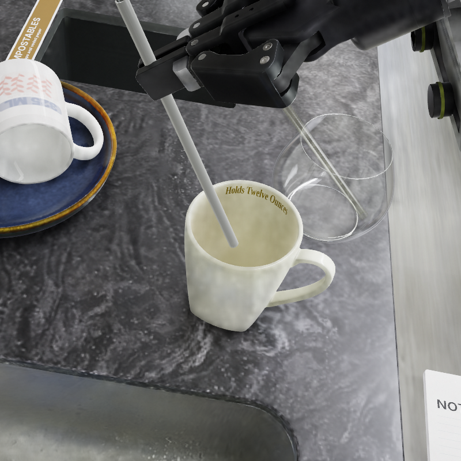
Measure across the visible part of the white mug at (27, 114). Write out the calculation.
Actual size: about 12.2 cm
Endpoints: (0, 62), (59, 175)
Size in pixels = sqrt((59 - 0)^2 + (175 - 62)^2) = 127 px
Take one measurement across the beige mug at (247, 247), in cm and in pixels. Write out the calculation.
Actual size: about 10.4 cm
Endpoints: (186, 278), (301, 221)
Size in pixels = sqrt((301 - 186)^2 + (278 - 221)^2) = 128 px
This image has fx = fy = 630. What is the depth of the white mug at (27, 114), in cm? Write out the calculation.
Depth = focal length * actual size / size in pixels = 630 * 12.2 / 127 = 60.5 cm
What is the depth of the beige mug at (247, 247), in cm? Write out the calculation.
Depth = focal length * actual size / size in pixels = 630 * 10.4 / 128 = 51.2 cm
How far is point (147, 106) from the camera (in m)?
0.739
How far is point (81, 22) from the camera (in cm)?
86.0
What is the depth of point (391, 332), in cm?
58.0
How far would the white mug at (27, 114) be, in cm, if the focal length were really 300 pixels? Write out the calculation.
Depth = focal length * actual size / size in pixels = 300 * 12.2 / 127 = 28.8 cm
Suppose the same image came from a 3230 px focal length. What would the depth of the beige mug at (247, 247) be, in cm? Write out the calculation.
Depth = focal length * actual size / size in pixels = 3230 * 10.4 / 128 = 262.4 cm
